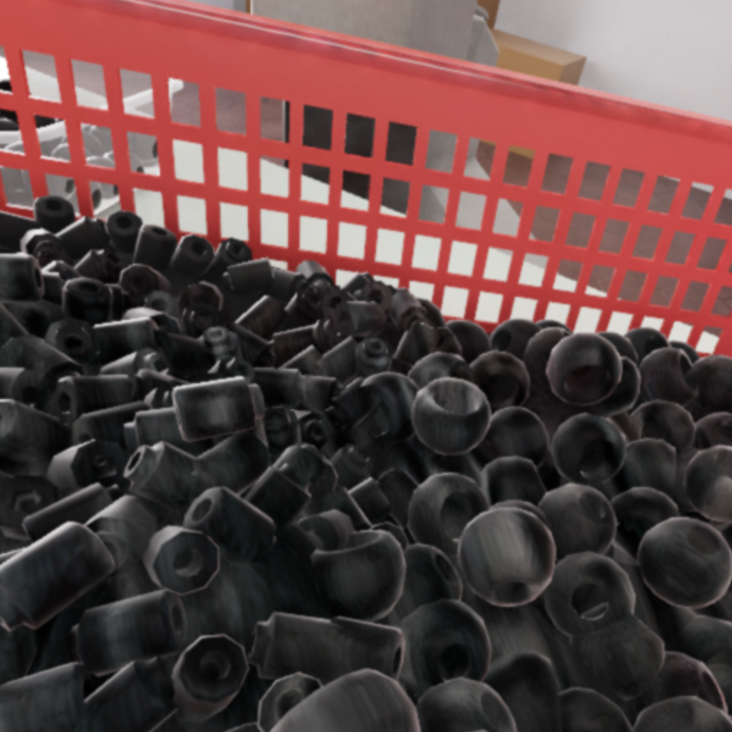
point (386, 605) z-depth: 88 mm
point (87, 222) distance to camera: 152 mm
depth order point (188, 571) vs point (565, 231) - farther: point (565, 231)
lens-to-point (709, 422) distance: 136 mm
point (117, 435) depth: 96 mm
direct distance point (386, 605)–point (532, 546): 26 mm
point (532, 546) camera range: 90 mm
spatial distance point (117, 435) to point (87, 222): 78 mm
